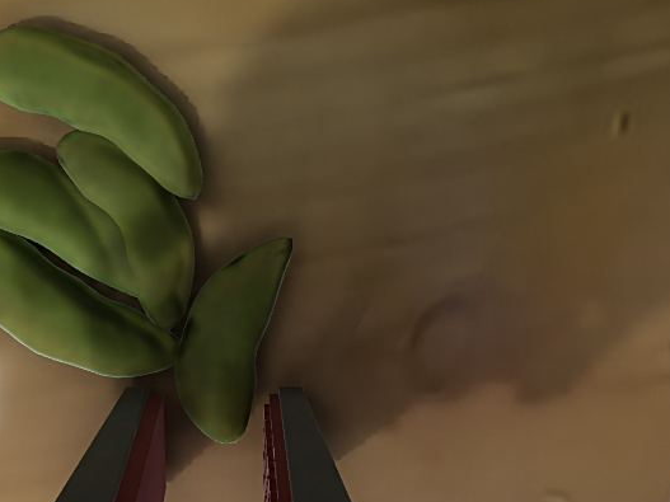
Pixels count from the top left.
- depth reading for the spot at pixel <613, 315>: 0.16 meters
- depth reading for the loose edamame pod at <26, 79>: 0.13 meters
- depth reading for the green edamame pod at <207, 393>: 0.15 meters
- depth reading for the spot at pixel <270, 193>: 0.15 meters
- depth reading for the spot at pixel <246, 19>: 0.14 meters
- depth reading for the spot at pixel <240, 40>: 0.14 meters
